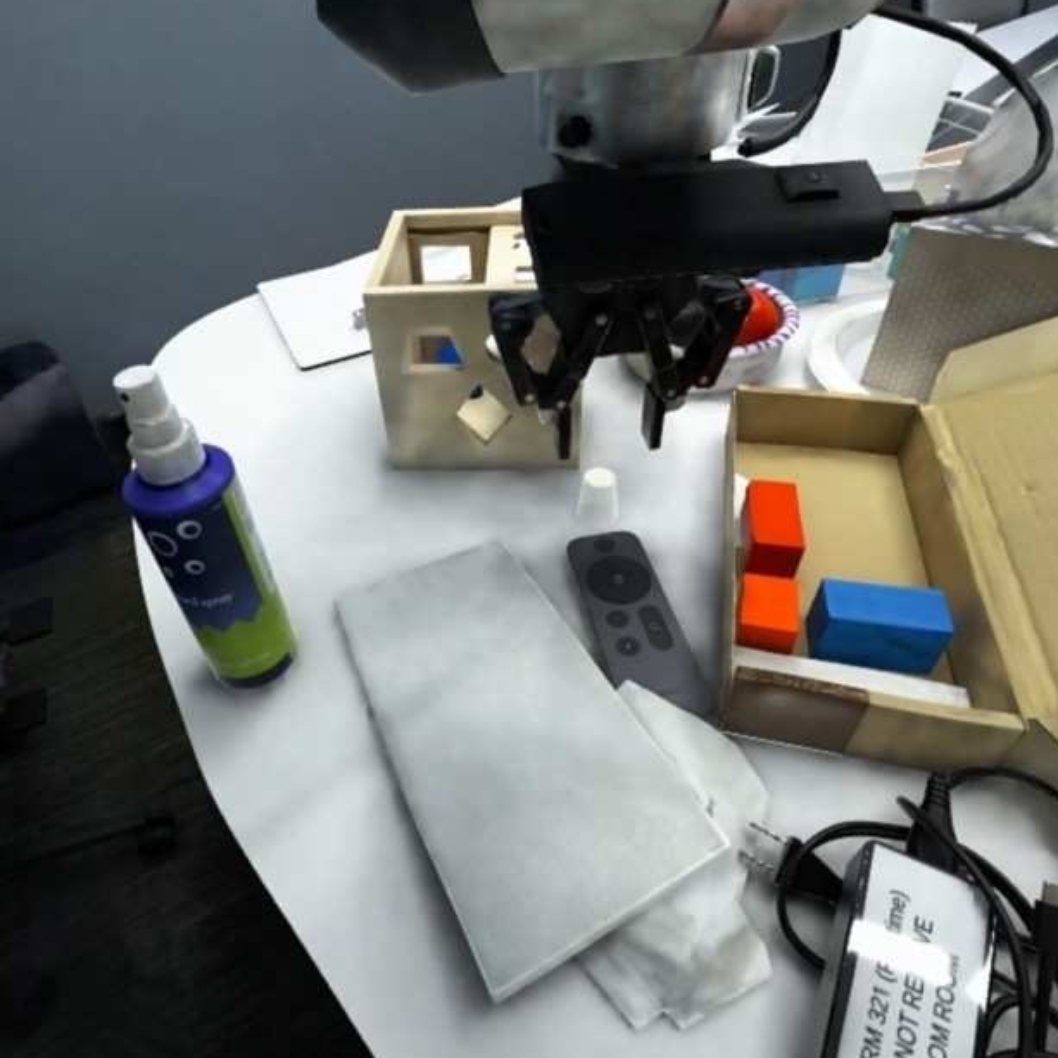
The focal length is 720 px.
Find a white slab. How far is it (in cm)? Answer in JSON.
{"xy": [510, 770], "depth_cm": 34.5}
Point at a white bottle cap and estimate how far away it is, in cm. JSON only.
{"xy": [594, 511], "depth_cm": 47.9}
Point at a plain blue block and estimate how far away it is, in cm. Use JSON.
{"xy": [870, 632], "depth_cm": 37.7}
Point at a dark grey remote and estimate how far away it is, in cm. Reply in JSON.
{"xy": [667, 665], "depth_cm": 39.3}
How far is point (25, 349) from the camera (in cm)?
160.2
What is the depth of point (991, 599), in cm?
36.8
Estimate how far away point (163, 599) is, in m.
0.46
